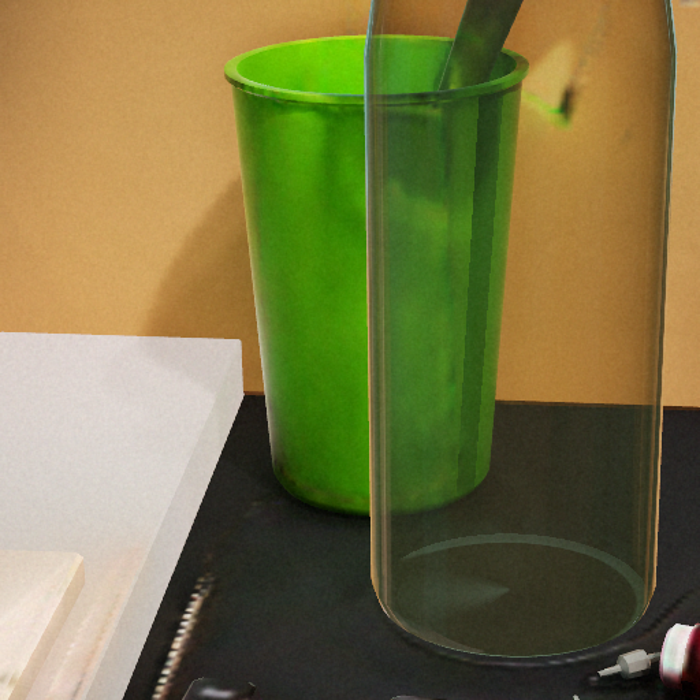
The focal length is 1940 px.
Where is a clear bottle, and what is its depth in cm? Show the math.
Location: (525, 182)
Edges: (368, 328), (665, 328)
Apparent span = 665 − 368 = 297 px
True span ≈ 6.2 cm
Depth = focal length × true span / apparent span = 1940 × 6.2 / 297 = 40.5 cm
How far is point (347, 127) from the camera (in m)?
0.444
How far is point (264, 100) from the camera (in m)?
0.453
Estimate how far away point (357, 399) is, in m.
0.472
